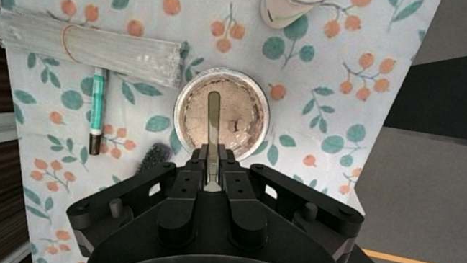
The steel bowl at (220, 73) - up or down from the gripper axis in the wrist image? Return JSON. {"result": "up"}
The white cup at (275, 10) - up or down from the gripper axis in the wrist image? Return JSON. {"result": "up"}
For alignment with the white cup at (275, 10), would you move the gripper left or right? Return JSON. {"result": "right"}
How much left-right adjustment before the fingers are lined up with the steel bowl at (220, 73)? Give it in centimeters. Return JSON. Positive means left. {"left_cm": -0.8}
